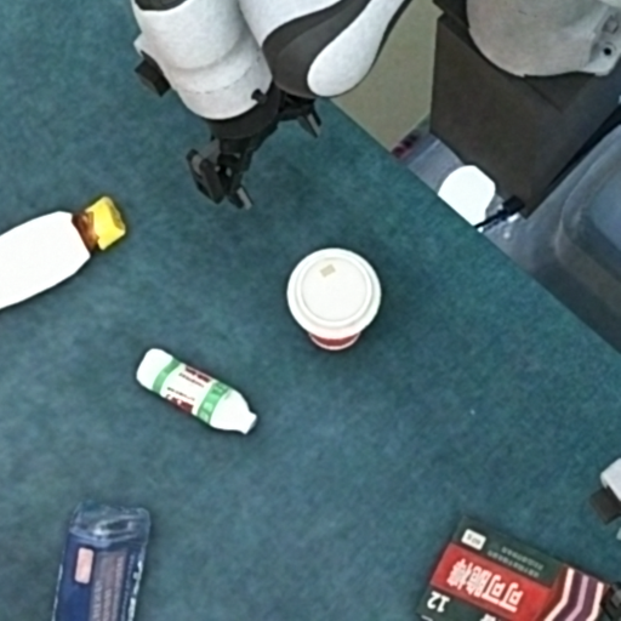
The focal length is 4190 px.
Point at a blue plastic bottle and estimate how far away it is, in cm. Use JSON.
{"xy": [90, 584], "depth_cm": 392.6}
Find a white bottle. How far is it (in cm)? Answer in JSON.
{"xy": [10, 254], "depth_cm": 403.8}
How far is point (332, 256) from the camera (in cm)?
394.2
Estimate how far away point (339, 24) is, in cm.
353.6
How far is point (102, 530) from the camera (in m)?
3.941
